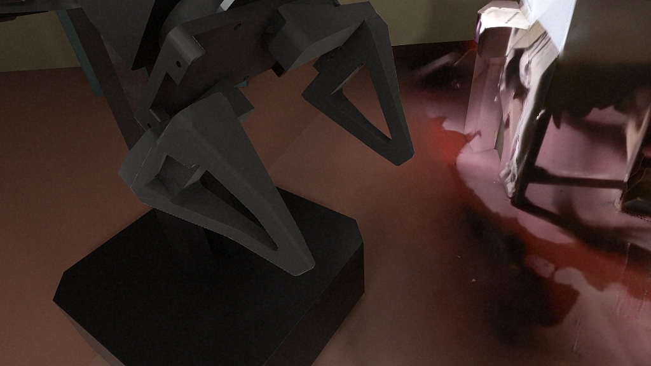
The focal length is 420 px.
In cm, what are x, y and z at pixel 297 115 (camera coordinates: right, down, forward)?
(-13.9, -33.9, 208.5)

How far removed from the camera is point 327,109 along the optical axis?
0.849 ft

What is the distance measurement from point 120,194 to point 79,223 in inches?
7.41

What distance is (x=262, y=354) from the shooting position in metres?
0.85

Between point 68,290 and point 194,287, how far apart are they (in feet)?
1.03

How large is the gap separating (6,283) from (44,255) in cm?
13.4

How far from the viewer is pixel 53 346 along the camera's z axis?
1.18 metres

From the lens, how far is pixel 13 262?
1.44 metres

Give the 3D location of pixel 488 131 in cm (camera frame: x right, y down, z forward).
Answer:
(66.0, -20.7, 168.3)

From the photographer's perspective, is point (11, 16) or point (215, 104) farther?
point (11, 16)

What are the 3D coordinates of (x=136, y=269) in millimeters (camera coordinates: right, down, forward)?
(-479, 220, 1055)

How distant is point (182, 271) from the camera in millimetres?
1040

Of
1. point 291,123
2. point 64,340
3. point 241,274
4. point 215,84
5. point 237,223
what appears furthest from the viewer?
point 291,123

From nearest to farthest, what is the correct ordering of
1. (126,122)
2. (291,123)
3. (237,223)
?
(237,223)
(126,122)
(291,123)

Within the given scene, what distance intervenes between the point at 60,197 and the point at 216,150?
1.89 m

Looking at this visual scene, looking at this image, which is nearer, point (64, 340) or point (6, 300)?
point (64, 340)

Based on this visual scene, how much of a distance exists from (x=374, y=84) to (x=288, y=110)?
1.94m

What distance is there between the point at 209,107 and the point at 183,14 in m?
0.06

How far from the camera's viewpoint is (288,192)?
124.5 cm

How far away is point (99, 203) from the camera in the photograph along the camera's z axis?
166.0 centimetres

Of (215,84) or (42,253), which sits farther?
(42,253)

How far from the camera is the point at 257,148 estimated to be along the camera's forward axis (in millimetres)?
1881

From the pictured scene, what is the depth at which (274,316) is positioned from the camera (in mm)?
920
